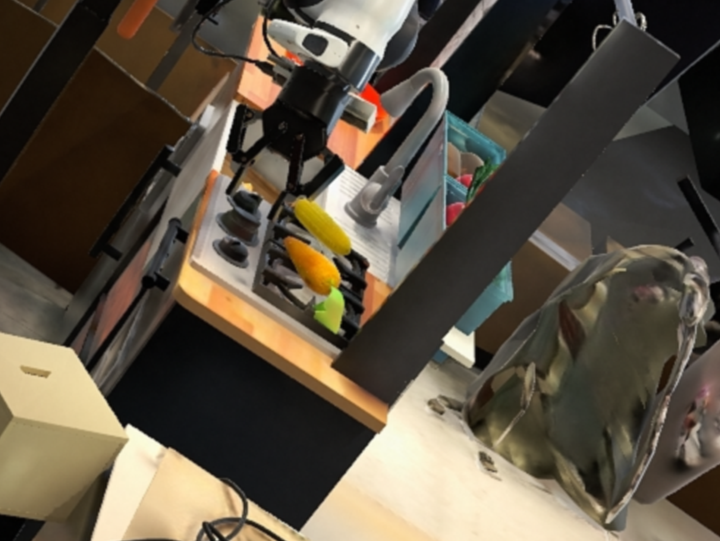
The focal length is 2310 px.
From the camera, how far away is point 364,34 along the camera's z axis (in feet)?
8.627

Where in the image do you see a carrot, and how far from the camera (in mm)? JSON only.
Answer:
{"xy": [320, 274], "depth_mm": 2639}

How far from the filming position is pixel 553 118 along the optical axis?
2.473 meters

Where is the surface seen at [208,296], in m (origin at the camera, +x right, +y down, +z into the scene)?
(-0.166, 0.029, 2.548)

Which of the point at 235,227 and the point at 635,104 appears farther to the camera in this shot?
the point at 235,227

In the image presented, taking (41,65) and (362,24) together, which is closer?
(362,24)

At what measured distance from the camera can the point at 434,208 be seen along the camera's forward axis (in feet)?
9.208

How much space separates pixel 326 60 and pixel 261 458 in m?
0.458

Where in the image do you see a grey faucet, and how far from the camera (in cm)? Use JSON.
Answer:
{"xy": [393, 100], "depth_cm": 307.8}

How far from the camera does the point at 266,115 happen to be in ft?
8.701

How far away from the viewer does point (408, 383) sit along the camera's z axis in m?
2.608

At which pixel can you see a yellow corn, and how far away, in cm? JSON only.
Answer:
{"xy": [338, 242], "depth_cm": 278.0}

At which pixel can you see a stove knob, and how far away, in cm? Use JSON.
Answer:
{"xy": [241, 254], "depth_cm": 263.3}

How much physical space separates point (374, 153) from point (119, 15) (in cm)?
91.4

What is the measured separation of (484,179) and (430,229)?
0.089m

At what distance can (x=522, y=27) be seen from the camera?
3129 millimetres

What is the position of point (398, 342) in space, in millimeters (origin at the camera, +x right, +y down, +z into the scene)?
(43, 80, 2582)

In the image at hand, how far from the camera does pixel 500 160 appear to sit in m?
3.071

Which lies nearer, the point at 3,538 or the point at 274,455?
the point at 3,538

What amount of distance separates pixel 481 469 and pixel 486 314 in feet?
5.376

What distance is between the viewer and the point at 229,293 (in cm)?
259.0
